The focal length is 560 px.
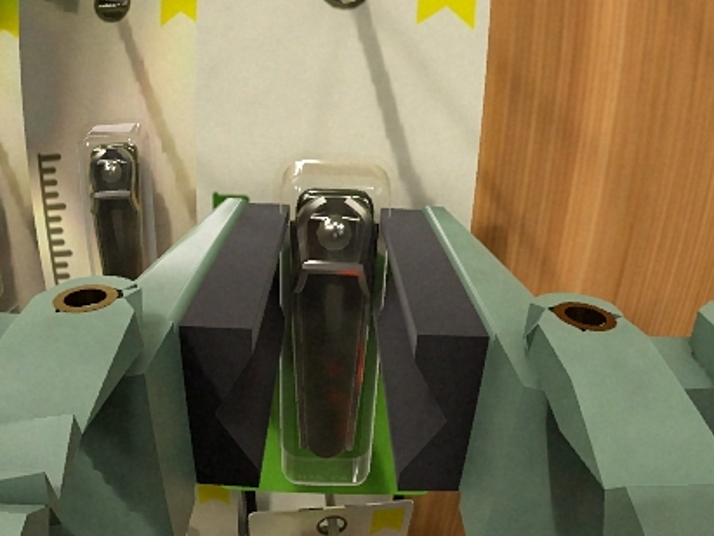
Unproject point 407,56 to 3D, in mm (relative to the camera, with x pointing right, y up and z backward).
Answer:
(9, 38, -96)

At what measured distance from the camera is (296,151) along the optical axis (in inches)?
3.98

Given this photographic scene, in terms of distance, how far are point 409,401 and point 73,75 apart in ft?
0.40

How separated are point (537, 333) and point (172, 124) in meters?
0.13

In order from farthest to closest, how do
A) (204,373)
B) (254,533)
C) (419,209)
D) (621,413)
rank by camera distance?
1. (254,533)
2. (419,209)
3. (204,373)
4. (621,413)

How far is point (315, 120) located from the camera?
99 mm

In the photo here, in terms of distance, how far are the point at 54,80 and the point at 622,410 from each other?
0.490 feet

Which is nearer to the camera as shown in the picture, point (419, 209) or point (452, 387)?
point (452, 387)

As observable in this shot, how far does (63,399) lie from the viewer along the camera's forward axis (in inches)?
1.31

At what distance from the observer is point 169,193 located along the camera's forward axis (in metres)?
0.15

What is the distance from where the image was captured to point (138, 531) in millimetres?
49

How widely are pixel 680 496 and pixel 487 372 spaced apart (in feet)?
0.10

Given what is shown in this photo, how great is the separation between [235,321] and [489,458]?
0.03 metres

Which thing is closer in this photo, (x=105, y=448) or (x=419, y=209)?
(x=105, y=448)

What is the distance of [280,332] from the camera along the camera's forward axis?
9.2 cm

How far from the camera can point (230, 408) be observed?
2.45 inches

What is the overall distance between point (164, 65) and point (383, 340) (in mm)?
97

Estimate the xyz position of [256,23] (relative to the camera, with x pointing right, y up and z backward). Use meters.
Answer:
(-0.018, 0.044, -0.093)

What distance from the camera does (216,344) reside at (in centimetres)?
5.5

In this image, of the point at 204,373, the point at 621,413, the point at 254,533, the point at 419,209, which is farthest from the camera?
the point at 254,533

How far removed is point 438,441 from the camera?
2.37 inches

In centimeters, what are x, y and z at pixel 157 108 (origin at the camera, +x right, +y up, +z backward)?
(-5.3, 4.3, -14.1)

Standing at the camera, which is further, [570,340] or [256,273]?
[256,273]
